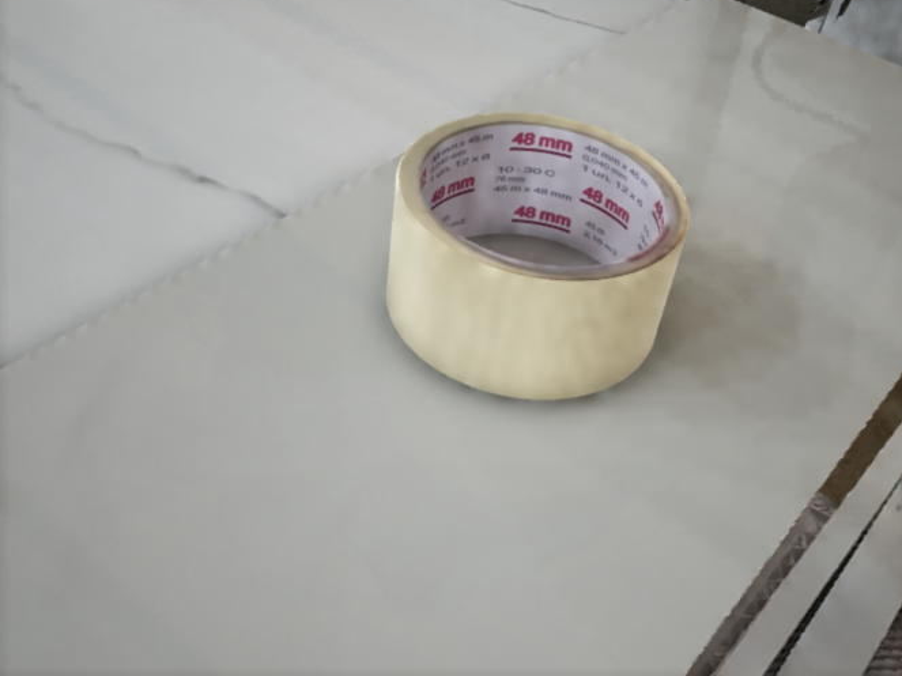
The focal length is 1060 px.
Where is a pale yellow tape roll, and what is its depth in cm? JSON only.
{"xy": [489, 342], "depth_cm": 30.8}
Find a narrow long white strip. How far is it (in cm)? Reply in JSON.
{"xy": [774, 624], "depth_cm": 60.7}
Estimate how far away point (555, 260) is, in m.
0.38
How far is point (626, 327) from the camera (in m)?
0.31
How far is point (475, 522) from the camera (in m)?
0.28
